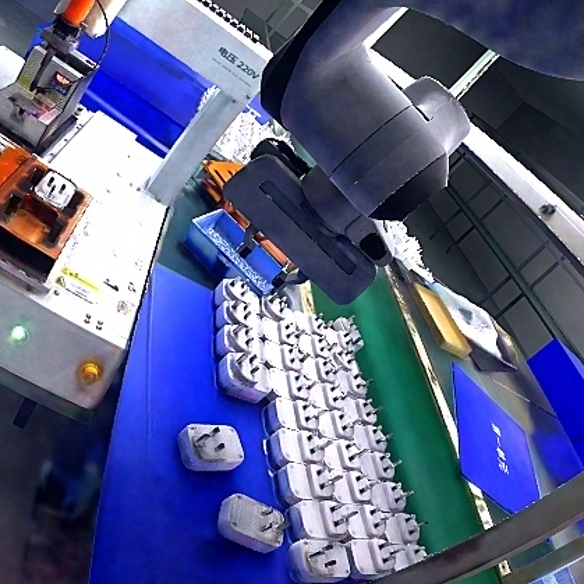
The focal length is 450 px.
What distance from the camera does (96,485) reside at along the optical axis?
1129mm

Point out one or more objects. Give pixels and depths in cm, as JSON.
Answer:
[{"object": "white electrical adapter", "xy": [56, 198], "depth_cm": 61.4}]

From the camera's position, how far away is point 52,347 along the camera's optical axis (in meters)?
0.581

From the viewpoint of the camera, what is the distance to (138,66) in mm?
1284

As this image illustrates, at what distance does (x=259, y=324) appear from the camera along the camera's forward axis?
0.779m

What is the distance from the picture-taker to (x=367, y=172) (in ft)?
1.084

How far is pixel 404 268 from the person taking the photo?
1776 millimetres

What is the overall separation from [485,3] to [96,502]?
1.337 m

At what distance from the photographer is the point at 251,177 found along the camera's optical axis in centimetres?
47.2

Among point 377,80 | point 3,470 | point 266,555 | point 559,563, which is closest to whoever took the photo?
point 377,80

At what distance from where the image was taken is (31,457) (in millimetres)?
1042

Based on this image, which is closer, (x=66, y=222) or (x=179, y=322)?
(x=66, y=222)

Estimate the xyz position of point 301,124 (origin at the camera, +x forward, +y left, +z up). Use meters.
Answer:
(0.340, -0.007, 0.132)

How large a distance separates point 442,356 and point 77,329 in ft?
3.709

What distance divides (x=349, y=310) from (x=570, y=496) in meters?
0.827

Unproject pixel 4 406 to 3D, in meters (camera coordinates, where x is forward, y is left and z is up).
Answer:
(1.077, 0.807, -0.339)

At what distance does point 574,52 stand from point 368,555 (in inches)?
24.68
